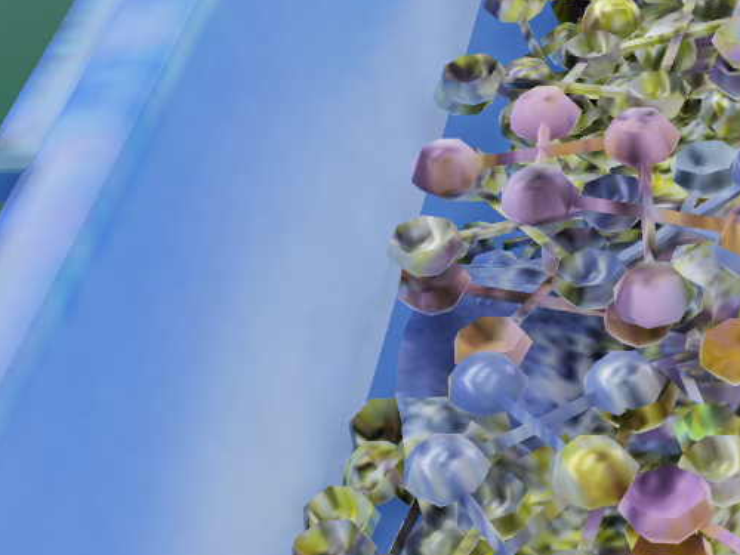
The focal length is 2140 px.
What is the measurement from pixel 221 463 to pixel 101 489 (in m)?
0.027

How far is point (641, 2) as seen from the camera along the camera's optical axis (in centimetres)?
34.2

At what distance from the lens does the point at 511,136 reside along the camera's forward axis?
11.41 inches

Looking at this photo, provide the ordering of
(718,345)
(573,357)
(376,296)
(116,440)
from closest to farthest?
(116,440) < (718,345) < (573,357) < (376,296)

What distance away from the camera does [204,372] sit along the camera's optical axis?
0.247 m

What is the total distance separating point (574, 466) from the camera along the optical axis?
0.223 metres

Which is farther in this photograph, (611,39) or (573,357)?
(611,39)

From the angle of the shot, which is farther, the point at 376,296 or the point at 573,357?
the point at 376,296

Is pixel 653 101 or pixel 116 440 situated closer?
pixel 116 440

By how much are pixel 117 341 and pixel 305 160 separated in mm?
62

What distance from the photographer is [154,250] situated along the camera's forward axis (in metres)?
0.242

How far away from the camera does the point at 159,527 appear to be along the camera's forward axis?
0.755 feet

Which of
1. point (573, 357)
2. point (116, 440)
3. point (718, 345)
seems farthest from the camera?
point (573, 357)

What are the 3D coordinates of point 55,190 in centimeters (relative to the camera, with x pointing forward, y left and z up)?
(23.0, 3.4, 0.9)

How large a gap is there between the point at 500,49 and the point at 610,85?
0.043 metres

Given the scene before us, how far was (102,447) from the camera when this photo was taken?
223mm

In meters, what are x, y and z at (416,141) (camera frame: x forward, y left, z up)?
(0.323, -0.007, 0.021)

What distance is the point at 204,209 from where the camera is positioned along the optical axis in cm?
25.6

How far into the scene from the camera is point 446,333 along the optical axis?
0.886 feet

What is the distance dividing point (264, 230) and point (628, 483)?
0.219ft

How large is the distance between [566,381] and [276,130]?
1.96 inches

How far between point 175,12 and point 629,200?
6.2 cm

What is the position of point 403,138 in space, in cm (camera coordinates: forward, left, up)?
(31.9, -0.5, 2.1)
